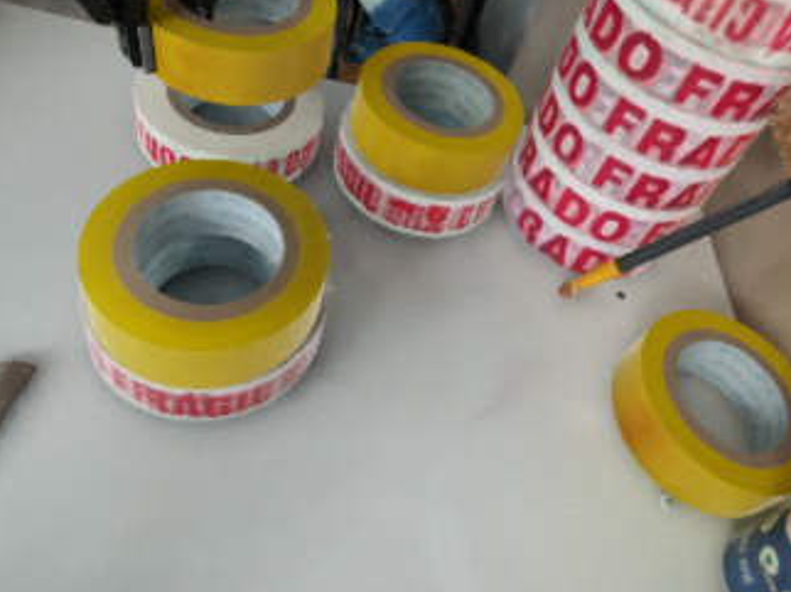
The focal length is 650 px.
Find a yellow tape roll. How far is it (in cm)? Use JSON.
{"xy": [241, 327], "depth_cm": 32.4}
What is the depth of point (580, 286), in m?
0.480
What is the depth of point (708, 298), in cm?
53.7
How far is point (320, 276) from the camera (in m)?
0.356
